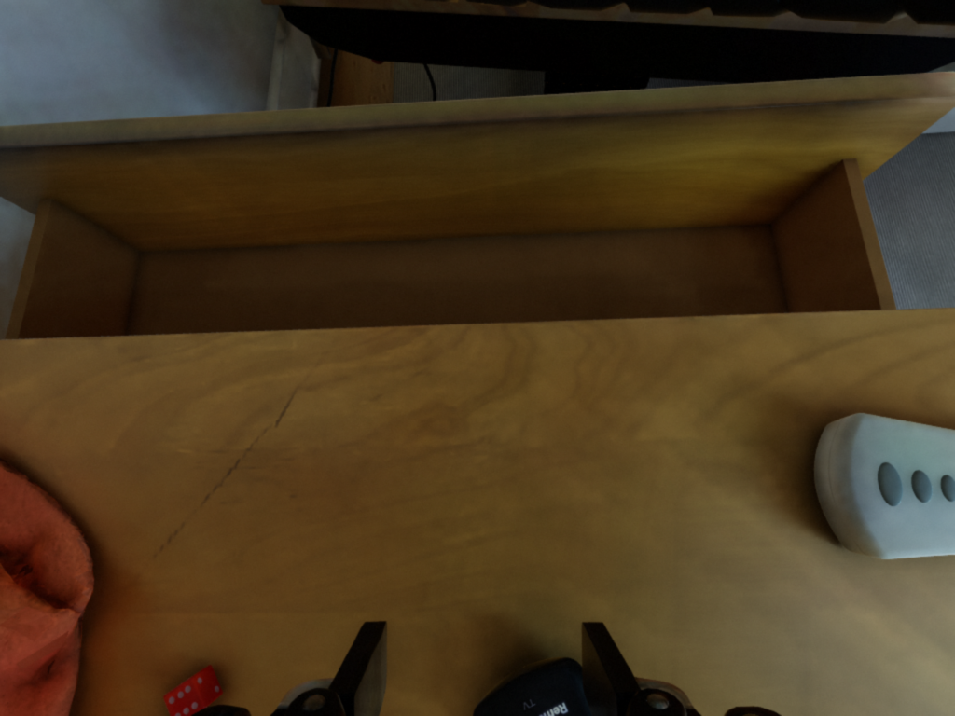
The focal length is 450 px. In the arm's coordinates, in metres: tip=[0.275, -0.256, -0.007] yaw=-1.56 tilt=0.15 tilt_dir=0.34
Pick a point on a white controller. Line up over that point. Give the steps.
White controller: at (910, 489)
Where the gripper would land: (488, 593)
Error right in the picture ≈ 0.179 m
Error up in the picture ≈ 0.049 m
Picture right, in the arm's axes = (cos(yaw), sin(yaw)) = (cos(-1.56), sin(-1.56)) = (0.011, -1.000)
Picture up, in the arm's axes = (-sin(yaw), cos(yaw)) = (1.000, 0.011)
Move = error right × picture right + error up × picture up = 0.179 × (0.011, -1.000) + 0.049 × (1.000, 0.011) = (0.051, -0.178) m
Goal = tip + move = (0.275, -0.256) + (0.051, -0.178) = (0.326, -0.434) m
Length of the move = √(0.051² + (-0.178)²) = 0.185 m
Already lined up (within 0.02 m)? 0.185 ≥ 0.02, so no
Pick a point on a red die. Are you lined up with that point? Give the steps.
Red die: at (185, 701)
Where the gripper would land: (488, 593)
Error right in the picture ≈ -0.132 m
Error up in the picture ≈ -0.042 m
Picture right, in the arm's axes = (cos(yaw), sin(yaw)) = (cos(-1.56), sin(-1.56)) = (0.011, -1.000)
Picture up, in the arm's axes = (-sin(yaw), cos(yaw)) = (1.000, 0.011)
Move = error right × picture right + error up × picture up = -0.132 × (0.011, -1.000) + (-0.042) × (1.000, 0.011) = (-0.043, 0.132) m
Goal = tip + move = (0.275, -0.256) + (-0.043, 0.132) = (0.232, -0.124) m
Length of the move = √((-0.043)² + 0.132²) = 0.139 m
Lined up (within 0.02 m)? 0.139 ≥ 0.02, so no
